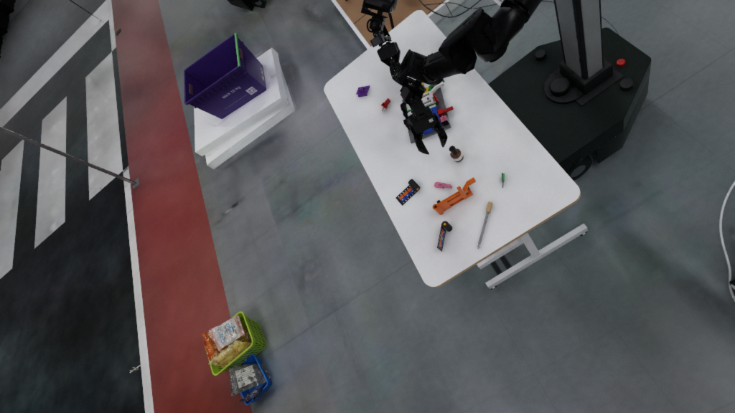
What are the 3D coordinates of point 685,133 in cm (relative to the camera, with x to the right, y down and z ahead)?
(148.0, -34.2, 198.5)

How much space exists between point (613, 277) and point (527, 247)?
0.424 meters

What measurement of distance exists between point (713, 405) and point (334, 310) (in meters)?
1.787

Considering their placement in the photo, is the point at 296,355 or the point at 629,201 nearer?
the point at 629,201

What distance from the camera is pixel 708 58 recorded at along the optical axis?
80.71 inches

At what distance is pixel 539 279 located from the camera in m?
2.068

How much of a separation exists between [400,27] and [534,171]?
1.008m

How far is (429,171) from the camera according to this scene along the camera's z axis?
5.459 ft

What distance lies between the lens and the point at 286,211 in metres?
3.043

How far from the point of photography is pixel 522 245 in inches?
85.14

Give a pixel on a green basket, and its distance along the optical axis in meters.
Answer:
(232, 352), 2.566 meters

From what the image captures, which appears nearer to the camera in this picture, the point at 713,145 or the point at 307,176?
the point at 713,145

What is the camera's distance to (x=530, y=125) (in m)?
2.031

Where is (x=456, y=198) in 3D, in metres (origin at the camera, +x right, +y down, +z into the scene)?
(0.317, -0.027, 1.527)

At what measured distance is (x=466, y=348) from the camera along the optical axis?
2120mm

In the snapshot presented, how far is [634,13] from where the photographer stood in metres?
2.311

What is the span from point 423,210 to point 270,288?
160.4 centimetres

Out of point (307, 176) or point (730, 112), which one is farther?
point (307, 176)
